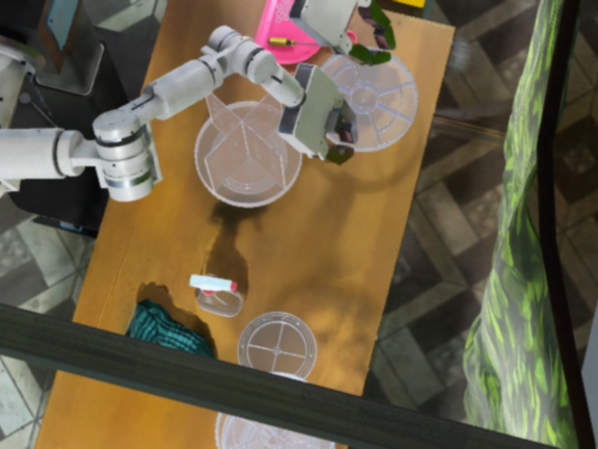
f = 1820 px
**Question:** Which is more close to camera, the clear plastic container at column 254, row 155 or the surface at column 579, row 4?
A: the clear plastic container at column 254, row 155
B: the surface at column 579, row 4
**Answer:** B: the surface at column 579, row 4

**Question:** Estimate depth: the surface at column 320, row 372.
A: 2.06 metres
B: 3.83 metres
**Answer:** B: 3.83 metres

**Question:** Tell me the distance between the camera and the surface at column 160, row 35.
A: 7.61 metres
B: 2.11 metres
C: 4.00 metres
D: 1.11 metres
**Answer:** C: 4.00 metres

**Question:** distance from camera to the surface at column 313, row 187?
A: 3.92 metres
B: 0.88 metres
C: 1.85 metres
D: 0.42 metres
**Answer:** A: 3.92 metres

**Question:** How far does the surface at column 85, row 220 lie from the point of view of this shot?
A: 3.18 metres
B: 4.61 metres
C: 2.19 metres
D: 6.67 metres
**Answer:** B: 4.61 metres

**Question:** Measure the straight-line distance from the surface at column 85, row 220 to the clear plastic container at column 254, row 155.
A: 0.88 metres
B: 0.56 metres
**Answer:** A: 0.88 metres

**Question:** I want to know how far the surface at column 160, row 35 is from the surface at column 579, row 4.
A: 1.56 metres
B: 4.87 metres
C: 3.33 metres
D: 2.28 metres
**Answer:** A: 1.56 metres

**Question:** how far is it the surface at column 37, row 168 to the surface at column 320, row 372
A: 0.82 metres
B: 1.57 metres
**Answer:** A: 0.82 metres

